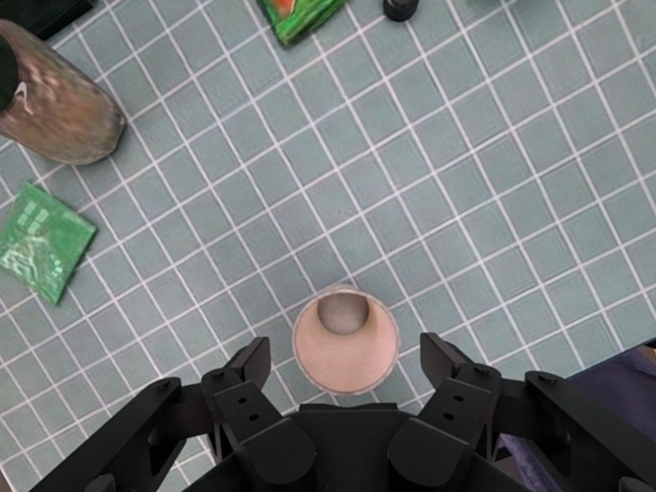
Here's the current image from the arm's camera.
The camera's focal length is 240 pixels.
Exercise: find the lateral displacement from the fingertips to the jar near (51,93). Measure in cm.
22 left
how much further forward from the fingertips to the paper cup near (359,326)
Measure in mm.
91
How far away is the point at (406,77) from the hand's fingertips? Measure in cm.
24
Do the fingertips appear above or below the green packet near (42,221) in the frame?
Below.
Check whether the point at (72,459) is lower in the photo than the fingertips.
Yes.
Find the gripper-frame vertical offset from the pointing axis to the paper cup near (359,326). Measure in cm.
2 down
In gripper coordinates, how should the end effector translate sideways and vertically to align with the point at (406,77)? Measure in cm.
6 right, then 21 up
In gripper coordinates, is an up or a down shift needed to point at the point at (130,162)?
up
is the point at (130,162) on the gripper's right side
No.
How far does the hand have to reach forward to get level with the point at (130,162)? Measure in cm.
10
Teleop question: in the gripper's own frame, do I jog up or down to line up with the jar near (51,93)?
up
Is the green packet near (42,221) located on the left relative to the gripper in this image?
Yes.
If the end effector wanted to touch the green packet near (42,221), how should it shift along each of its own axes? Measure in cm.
30 left, then 8 up, then 9 forward
